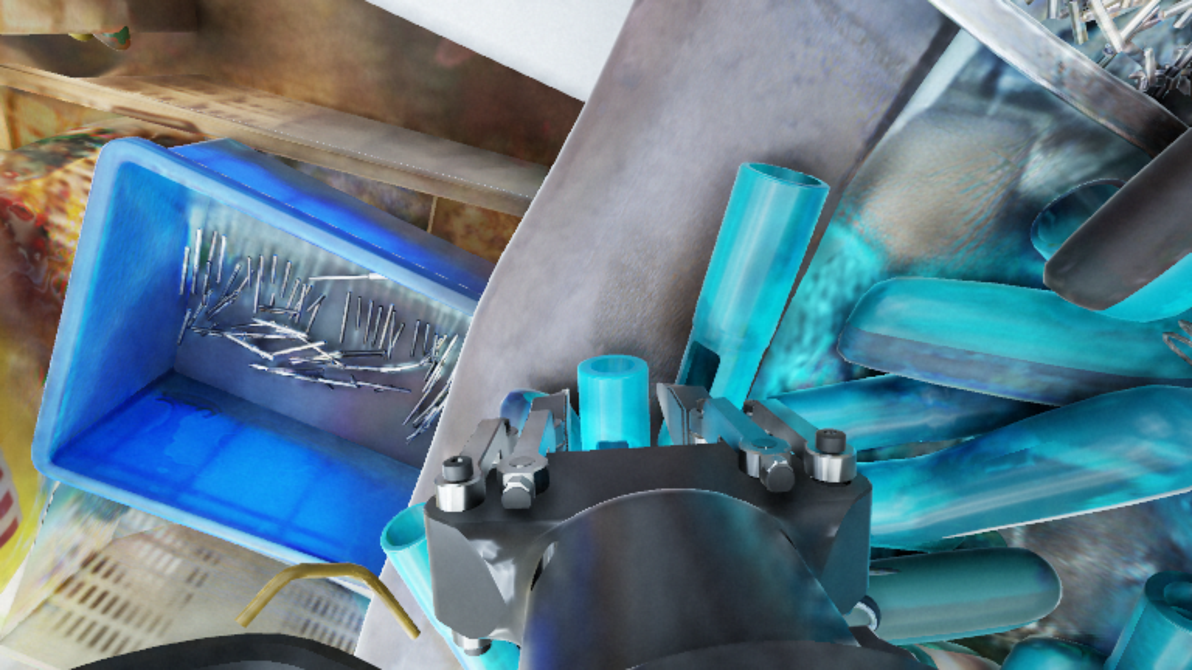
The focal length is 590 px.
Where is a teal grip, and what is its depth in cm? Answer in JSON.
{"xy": [1090, 439], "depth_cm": 16.7}
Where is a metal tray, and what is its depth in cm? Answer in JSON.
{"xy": [1070, 78], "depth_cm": 16.1}
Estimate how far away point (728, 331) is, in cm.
20.4
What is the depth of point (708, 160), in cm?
20.9
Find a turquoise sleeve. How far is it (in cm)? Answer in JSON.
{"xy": [606, 408], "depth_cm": 22.0}
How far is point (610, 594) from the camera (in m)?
0.07
